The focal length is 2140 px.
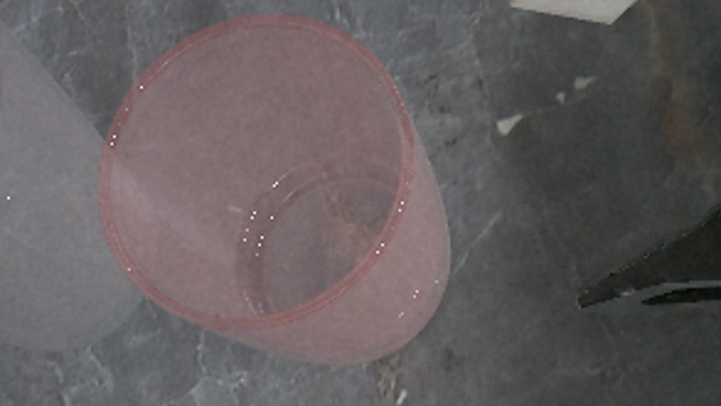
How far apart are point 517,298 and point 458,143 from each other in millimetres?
51

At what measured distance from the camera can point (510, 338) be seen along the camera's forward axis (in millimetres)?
610

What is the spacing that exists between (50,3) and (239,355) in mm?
138

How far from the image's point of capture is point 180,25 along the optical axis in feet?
2.197

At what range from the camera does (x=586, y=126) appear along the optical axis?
623mm

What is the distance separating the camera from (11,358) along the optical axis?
65.2 centimetres

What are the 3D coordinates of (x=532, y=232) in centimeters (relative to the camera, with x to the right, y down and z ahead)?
(5.0, 0.8, 61.8)

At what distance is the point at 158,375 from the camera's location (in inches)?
25.06

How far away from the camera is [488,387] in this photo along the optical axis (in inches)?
23.91

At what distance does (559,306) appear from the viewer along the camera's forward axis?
1.997 feet

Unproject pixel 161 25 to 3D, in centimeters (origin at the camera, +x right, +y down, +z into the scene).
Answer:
(-6.3, -5.6, 67.2)

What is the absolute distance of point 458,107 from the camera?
2.085 ft

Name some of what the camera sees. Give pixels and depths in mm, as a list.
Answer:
- pink glass (313,171): 629 mm
